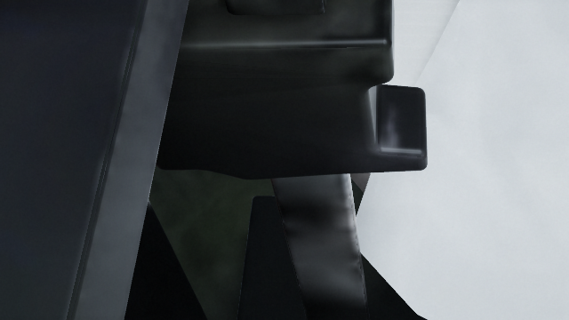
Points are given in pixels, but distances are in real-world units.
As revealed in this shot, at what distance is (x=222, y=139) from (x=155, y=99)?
63 millimetres

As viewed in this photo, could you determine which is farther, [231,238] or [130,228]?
[231,238]

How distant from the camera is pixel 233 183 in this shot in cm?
116.3

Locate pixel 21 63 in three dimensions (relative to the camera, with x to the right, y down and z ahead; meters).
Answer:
(-0.035, -0.013, 0.139)

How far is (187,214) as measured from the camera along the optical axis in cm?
114.9

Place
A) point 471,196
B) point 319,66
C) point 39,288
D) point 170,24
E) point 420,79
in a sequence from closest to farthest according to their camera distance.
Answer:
point 39,288 < point 170,24 < point 319,66 < point 471,196 < point 420,79

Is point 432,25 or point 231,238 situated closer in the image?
point 432,25

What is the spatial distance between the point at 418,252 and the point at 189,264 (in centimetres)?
86.5

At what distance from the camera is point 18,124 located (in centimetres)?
13.4

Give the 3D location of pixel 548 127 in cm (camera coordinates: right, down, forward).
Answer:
(7.1, -0.9, 28.0)

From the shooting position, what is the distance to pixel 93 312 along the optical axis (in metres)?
0.124

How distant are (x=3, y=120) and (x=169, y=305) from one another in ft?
1.431

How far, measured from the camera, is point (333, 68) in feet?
0.621

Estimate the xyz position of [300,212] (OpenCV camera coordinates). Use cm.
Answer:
(0.4, 1.2, 24.8)

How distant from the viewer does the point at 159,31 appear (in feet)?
0.489

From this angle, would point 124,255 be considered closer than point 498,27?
Yes

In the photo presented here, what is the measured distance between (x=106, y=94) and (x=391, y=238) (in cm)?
14.4

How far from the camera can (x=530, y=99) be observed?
0.286 m

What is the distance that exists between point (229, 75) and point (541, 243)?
0.107 m

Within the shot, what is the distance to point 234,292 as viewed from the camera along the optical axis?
1086mm

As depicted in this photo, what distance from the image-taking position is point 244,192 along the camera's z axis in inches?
45.46

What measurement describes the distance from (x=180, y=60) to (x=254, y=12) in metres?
0.016

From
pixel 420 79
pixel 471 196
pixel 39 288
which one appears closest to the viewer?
pixel 39 288
